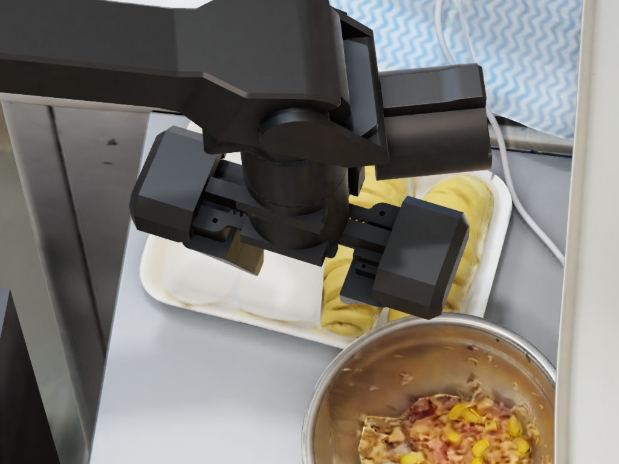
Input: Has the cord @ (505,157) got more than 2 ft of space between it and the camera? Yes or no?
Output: yes
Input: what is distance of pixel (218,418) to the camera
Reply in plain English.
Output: The distance between the lens and pixel (218,418) is 4.5 ft.
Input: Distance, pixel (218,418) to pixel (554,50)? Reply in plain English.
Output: Pixel (554,50) lies at a distance from pixel (218,418) of about 1.0 ft.
